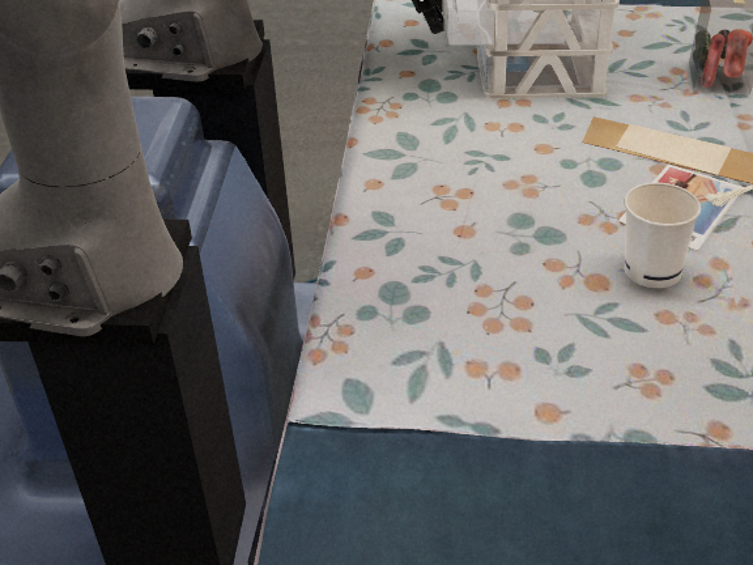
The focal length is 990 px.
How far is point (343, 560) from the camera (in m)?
0.752
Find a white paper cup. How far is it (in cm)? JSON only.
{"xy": [659, 216], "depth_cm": 101.6}
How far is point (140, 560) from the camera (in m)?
1.190
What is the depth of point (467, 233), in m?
1.071
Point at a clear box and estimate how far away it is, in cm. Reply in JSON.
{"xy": [727, 43], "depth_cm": 126.4}
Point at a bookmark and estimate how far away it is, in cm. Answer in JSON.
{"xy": [751, 170], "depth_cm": 116.0}
